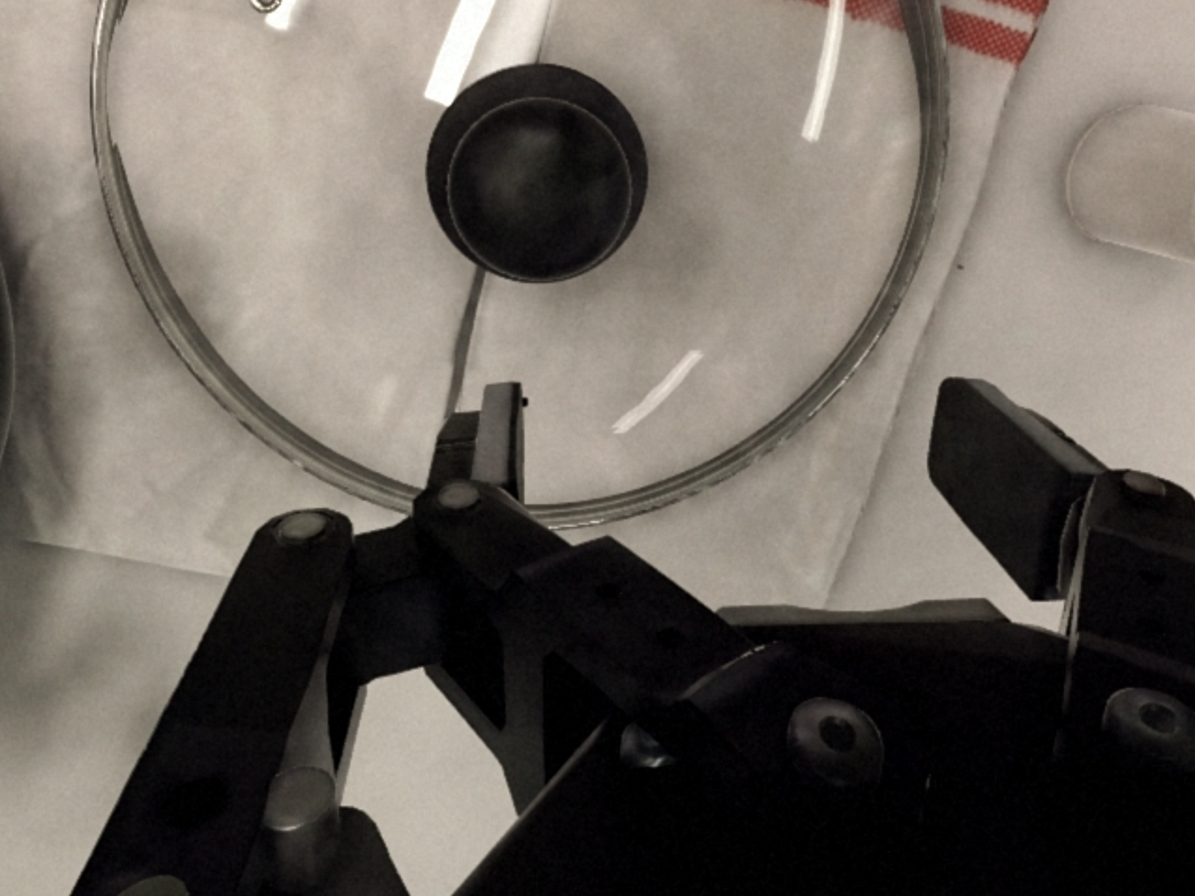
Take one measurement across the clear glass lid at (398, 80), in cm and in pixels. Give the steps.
True size ≈ 24.1 cm
Opposite edges: (91, 49), (949, 137)
Apparent size = sqrt((949 - 91)^2 + (137 - 49)^2) = 863 px
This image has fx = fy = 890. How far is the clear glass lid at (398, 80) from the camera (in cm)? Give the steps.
Depth = focal length * true size / apparent size = 890 * 24.1 / 863 = 24.9 cm
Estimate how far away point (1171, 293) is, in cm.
30.5
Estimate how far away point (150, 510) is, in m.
0.294
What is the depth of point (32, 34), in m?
0.238
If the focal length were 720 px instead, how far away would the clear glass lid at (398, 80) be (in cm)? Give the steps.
Depth = focal length * true size / apparent size = 720 * 24.1 / 863 = 20.1 cm
